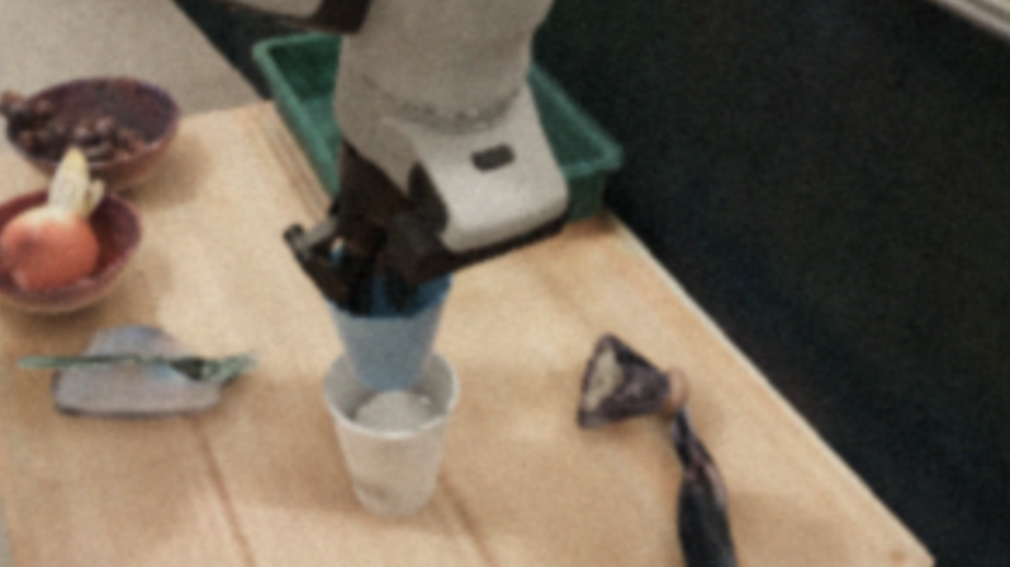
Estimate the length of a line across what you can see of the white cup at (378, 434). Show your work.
Physical size ≈ 7.1 cm
Edge pixels: (339, 436), (445, 432)
Size in pixels = sqrt((445 - 339)^2 + (436 - 432)^2) = 106 px
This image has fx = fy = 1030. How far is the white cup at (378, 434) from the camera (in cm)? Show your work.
Distance = focal length * physical size / size in pixels = 1030 * 7.1 / 106 = 69.0 cm
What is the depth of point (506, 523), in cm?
75.7
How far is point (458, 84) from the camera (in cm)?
44.9
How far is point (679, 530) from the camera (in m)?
0.737
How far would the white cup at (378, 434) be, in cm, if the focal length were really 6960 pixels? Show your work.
Distance = focal length * physical size / size in pixels = 6960 * 7.1 / 106 = 466.2 cm
